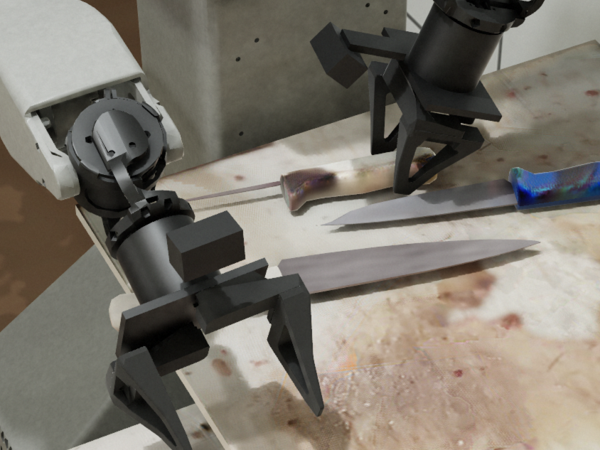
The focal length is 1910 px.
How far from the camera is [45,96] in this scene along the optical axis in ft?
4.268

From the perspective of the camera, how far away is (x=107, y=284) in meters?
2.066

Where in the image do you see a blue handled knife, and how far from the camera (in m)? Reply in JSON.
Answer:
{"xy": [576, 177], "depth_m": 1.478}

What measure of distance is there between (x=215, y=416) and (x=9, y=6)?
0.336 metres

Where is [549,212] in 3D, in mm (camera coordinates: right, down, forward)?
(194, -10, 1485)

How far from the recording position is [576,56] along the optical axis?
1643mm

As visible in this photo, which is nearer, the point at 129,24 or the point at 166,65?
the point at 166,65

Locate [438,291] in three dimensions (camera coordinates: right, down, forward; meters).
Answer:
(0.103, 0.050, 1.415)

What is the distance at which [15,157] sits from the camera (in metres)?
1.365

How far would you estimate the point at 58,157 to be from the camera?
4.193 ft

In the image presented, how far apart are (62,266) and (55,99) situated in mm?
1458

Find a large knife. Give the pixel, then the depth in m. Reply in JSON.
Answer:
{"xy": [394, 266], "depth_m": 1.420}

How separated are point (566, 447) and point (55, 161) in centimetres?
39.7

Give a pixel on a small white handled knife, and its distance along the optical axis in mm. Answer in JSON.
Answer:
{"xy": [338, 175], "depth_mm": 1482}

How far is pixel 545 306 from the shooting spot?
1404mm

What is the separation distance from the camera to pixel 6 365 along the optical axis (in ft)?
6.847

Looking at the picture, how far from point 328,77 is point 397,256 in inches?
8.74

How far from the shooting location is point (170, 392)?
2.015 m

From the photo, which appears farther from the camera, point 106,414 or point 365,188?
point 106,414

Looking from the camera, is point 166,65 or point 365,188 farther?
point 166,65
